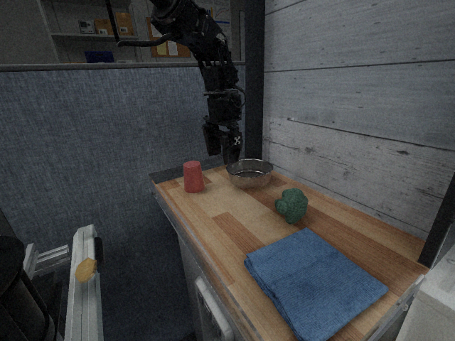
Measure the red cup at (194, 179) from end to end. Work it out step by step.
True span: about 6.3 cm
Edge pixels: (193, 160), (195, 193)
Span in pixels = sqrt((195 - 193)^2 + (193 - 160)^2) = 33 px
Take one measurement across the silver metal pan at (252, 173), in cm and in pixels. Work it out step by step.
True span: about 8.3 cm
Edge pixels: (228, 173), (270, 173)
Span in pixels = 270 - 228 = 42 px
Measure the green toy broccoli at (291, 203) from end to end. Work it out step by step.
True span: about 4.6 cm
Edge pixels: (282, 192), (302, 217)
Span in pixels = sqrt((302 - 282)^2 + (217 - 192)^2) = 32 px
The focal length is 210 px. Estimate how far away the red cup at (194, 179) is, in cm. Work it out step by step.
Distance from the camera = focal length * true span / span in pixels = 210 * 6.3 / 33 = 40.1 cm
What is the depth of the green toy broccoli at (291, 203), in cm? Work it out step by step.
Distance from the camera = focal length * true span / span in pixels = 210 * 4.6 / 32 = 30.2 cm
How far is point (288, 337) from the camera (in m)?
0.18
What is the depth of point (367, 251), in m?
0.26
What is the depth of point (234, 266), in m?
0.25
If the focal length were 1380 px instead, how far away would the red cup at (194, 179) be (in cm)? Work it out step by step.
Distance from the camera = focal length * true span / span in pixels = 1380 * 6.3 / 33 = 263.5 cm
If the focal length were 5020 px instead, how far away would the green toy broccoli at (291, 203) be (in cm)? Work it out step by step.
Distance from the camera = focal length * true span / span in pixels = 5020 * 4.6 / 32 = 721.6 cm
